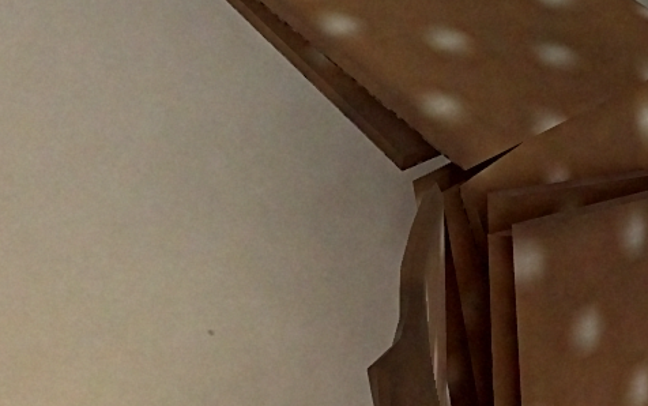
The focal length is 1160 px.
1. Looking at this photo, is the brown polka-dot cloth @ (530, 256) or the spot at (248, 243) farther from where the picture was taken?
The spot at (248, 243).
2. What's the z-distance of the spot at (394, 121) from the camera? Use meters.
0.254 m.
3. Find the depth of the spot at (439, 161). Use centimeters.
35.8 cm.
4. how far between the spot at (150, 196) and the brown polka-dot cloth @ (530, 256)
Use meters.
0.170 m.
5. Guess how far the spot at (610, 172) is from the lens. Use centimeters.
26.5 cm.
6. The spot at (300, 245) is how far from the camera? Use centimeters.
36.9 cm.
